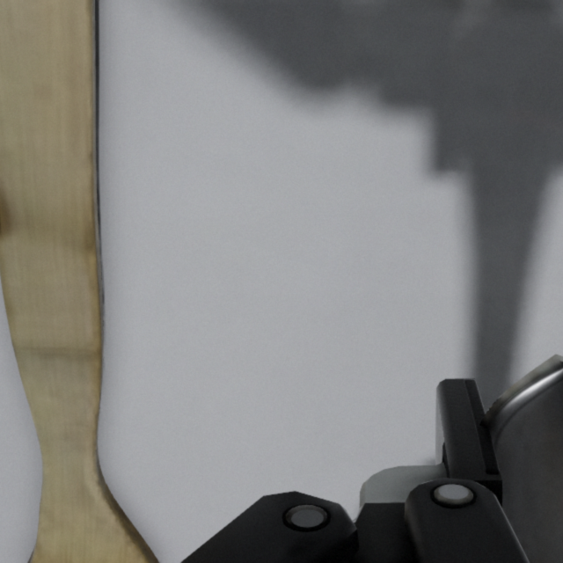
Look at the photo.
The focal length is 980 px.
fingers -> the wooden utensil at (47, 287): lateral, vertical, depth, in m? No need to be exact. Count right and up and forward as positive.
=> (-0.10, 0.00, 0.06)
